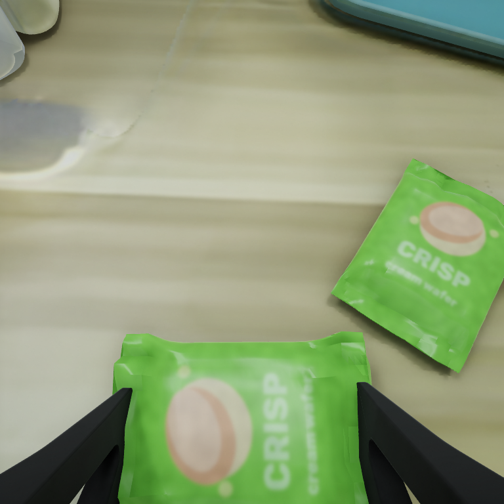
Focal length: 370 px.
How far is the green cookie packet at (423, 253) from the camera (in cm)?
12.9
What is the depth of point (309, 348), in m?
0.106
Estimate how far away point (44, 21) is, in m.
0.185
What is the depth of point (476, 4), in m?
0.203
